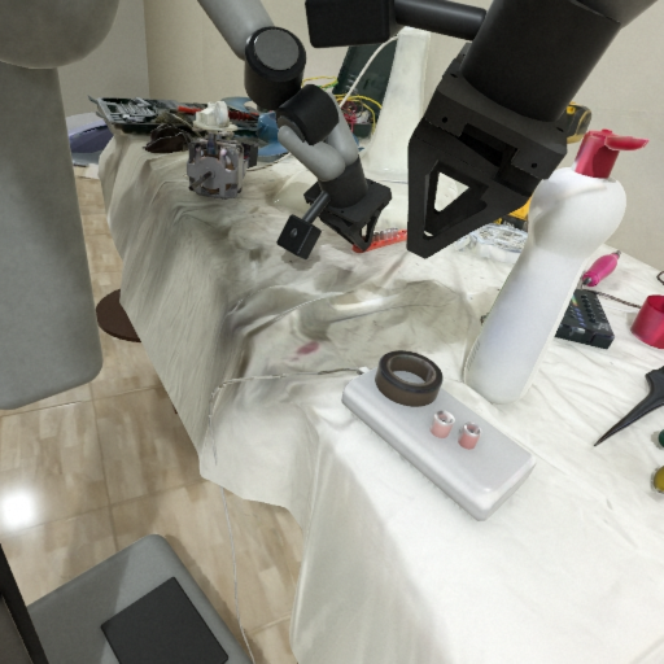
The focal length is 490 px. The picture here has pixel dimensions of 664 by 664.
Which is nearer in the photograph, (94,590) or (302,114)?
(302,114)

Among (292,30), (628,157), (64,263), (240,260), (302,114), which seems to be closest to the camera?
(64,263)

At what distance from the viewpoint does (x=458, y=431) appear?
0.38 m

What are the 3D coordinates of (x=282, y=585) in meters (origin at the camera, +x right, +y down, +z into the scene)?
(-0.123, 0.625, 1.205)

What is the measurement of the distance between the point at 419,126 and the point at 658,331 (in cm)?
49.0

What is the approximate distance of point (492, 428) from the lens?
385mm

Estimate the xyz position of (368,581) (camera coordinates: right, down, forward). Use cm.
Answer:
(2.5, 17.1, 33.5)

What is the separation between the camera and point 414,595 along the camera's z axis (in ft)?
1.01

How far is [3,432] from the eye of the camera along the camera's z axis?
4.850 ft

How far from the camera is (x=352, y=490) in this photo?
1.185ft

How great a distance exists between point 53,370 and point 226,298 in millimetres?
206

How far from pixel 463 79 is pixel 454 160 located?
0.122ft

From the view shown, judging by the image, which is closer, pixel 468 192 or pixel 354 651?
pixel 468 192

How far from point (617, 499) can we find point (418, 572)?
0.607ft

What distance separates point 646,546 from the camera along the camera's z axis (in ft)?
1.16

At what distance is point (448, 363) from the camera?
500 millimetres

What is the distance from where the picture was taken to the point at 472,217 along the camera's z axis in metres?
0.27
